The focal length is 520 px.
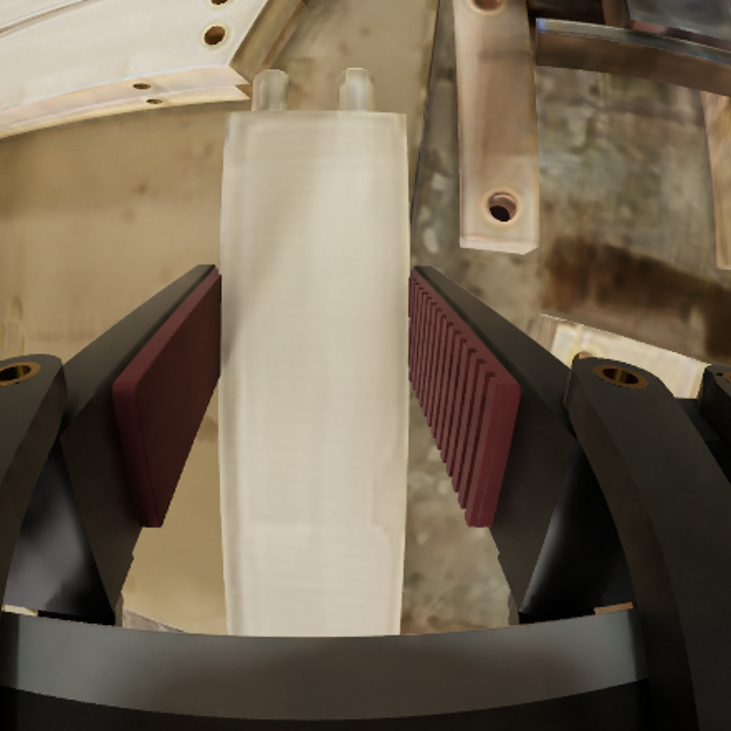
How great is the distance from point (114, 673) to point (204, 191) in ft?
0.692

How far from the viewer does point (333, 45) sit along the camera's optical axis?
7.24 inches

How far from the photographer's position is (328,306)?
0.372 feet

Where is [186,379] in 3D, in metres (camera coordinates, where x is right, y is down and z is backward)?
(-0.029, 0.002, -0.079)

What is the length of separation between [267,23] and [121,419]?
165 millimetres

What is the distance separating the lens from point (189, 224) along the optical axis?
0.676 ft

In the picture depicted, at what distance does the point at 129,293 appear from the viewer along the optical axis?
216 mm

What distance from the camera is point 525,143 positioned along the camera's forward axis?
0.499 feet

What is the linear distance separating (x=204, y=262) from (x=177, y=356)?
0.479ft

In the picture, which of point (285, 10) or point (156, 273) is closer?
point (285, 10)

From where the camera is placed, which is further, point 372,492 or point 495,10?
point 495,10

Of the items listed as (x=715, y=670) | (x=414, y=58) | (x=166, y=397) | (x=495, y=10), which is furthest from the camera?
(x=414, y=58)

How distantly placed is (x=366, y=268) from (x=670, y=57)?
116mm

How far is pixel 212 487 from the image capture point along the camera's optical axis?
0.734ft

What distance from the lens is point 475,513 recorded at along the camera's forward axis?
0.066 meters

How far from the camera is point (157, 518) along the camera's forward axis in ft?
0.201

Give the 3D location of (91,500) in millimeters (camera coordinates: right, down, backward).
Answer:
(-28, 14, -47)
